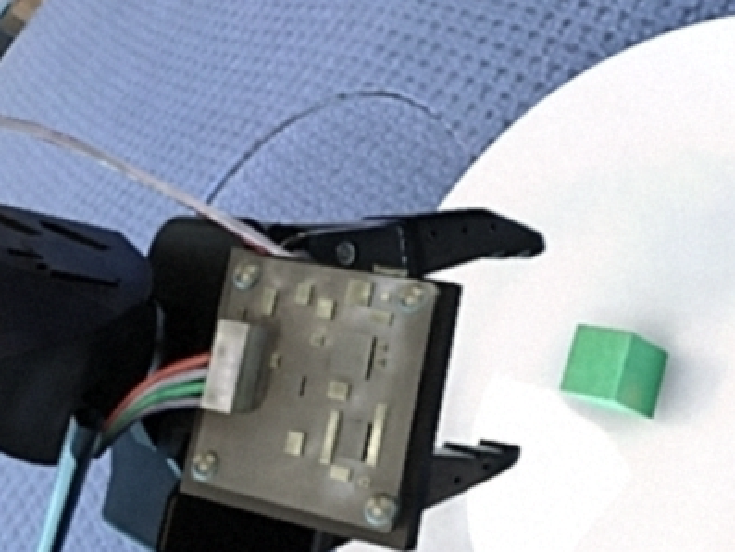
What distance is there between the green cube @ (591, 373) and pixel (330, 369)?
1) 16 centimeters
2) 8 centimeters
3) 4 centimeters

1

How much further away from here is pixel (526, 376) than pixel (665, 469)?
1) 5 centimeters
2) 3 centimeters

1

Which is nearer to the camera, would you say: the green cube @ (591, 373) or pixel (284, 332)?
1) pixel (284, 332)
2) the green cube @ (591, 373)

1

